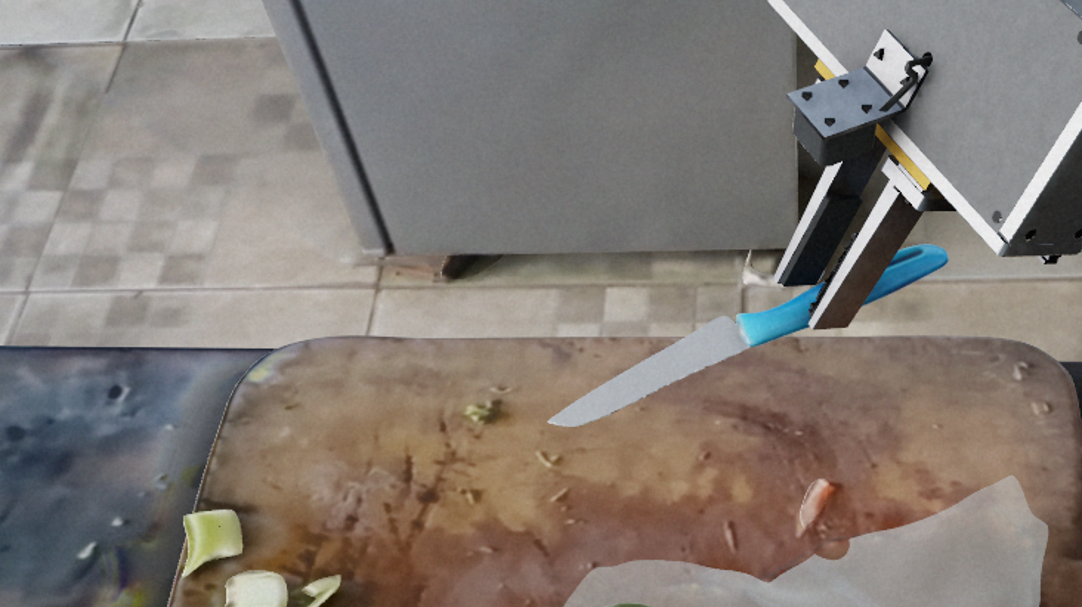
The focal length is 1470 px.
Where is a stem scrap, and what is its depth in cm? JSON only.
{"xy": [247, 595], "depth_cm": 61.4}
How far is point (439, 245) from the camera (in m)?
1.70
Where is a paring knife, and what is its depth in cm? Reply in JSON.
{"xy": [654, 374], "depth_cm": 61.2}
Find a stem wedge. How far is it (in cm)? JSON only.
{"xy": [218, 527], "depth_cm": 63.6}
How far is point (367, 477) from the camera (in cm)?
65.4
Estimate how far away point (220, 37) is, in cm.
203.2
